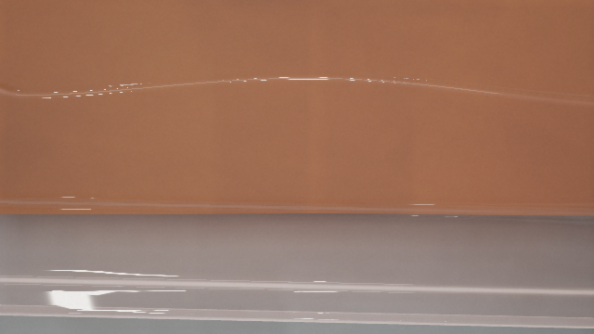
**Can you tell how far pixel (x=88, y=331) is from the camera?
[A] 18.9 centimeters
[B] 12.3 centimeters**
B

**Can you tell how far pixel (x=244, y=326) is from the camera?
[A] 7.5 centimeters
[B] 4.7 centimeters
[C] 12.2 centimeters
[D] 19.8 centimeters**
C

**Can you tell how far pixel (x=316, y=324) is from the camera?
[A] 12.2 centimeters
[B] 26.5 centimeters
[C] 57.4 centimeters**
A

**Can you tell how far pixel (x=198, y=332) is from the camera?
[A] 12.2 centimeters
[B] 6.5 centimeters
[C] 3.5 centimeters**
A

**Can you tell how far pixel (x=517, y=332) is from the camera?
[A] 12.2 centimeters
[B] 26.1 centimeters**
A

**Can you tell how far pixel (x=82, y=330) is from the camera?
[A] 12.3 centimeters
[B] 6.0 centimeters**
A

